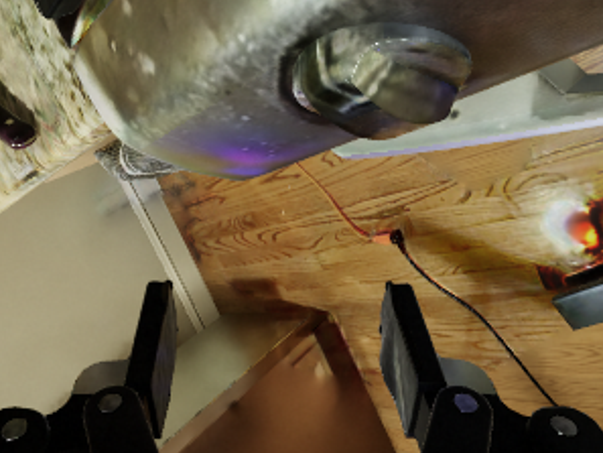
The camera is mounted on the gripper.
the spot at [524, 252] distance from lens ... 1.17 m.
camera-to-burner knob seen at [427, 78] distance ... 0.15 m.
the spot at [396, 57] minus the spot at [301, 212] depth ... -1.43 m.
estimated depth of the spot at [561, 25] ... 0.13 m.
